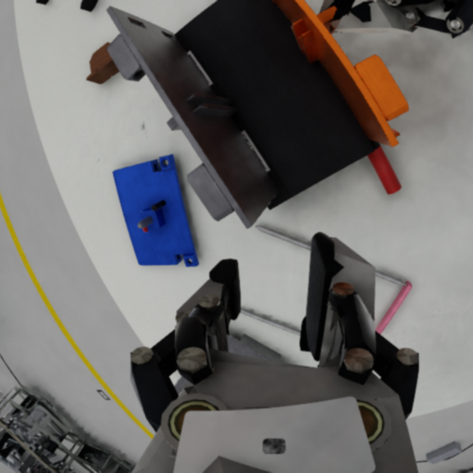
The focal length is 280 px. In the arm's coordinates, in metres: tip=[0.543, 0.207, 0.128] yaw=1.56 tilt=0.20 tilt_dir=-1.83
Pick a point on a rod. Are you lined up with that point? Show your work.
Rod: at (396, 304)
Spot straight below the gripper: (298, 208)
Gap right in the image ≈ 0.108 m
Gap up in the image ≈ -0.093 m
Image right, in the arm's axes = (cos(yaw), sin(yaw)) = (cos(1.56), sin(1.56)) = (0.011, 1.000)
Image up, in the arm's axes = (-sin(yaw), cos(yaw)) = (-1.000, 0.011)
Move = gap right × image right + gap up × image up = 0.108 × (0.011, 1.000) + (-0.093) × (-1.000, 0.011) = (0.094, 0.107) m
New position = tip + move = (0.543, 0.207) + (0.094, 0.107) = (0.637, 0.314) m
Length of the move = √(0.094² + 0.107²) = 0.142 m
Lined up (within 0.02 m)? 0.142 ≥ 0.02, so no
